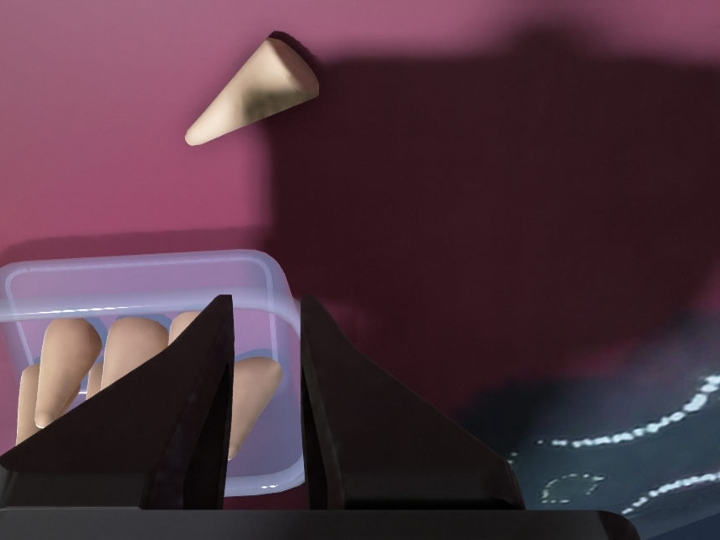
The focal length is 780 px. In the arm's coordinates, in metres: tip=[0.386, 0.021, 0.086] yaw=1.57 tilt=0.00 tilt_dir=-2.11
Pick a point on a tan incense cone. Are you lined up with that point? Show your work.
Tan incense cone: pixel (289, 76)
Spot straight below the gripper: (273, 163)
Offset right in the image ~ 0.004 m
Offset up in the image ~ 0.032 m
Image right, in the arm's axes = (cos(yaw), sin(yaw)) = (cos(1.57), sin(1.57)) = (0.001, 1.000)
Image up, in the arm's axes = (-sin(yaw), cos(yaw)) = (-1.000, 0.001)
Move = offset right * image right + offset up * image up = 0.004 * (0.001, 1.000) + 0.032 * (-1.000, 0.001) = (-0.032, 0.004) m
Goal = tip + move = (0.386, 0.021) + (-0.032, 0.004) = (0.354, 0.025) m
Distance to move = sqrt((-0.032)**2 + 0.004**2) = 0.032 m
Lined up (within 0.02 m)? 0.032 >= 0.02, so no
